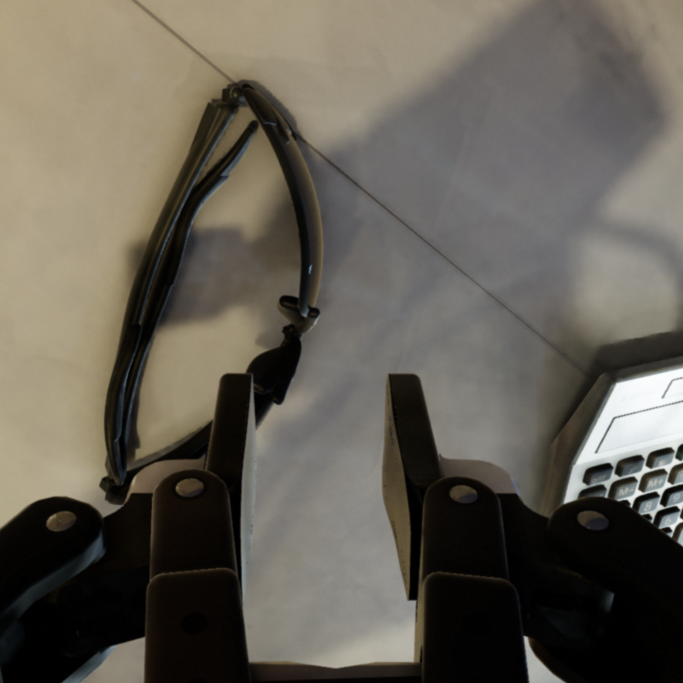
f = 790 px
Could you work out the distance between the black sunglasses at (x=274, y=373) and the spot at pixel (x=266, y=85)? A rough figure will do. Don't use digits. Three inches.
From the spot at pixel (x=580, y=91), how far is the spot at pixel (x=323, y=273)? A rough figure will do. Don't use digits. Four inches.
Between the spot at pixel (x=499, y=349) and the spot at pixel (x=577, y=397), how far is it? A rough figure will do. Don't use digits. Two inches.
Judge whether the black sunglasses at (x=274, y=373) lies more than 14 inches away from the camera. (Y/N) N.
How far back from the lens is the spot at pixel (x=580, y=91)? A rough figure will do. Don't use digits. Eleven inches.
Along the viewing direction, how far away is the spot at pixel (x=499, y=349)? A rough figure will do. Don't use digits. Thirteen inches.
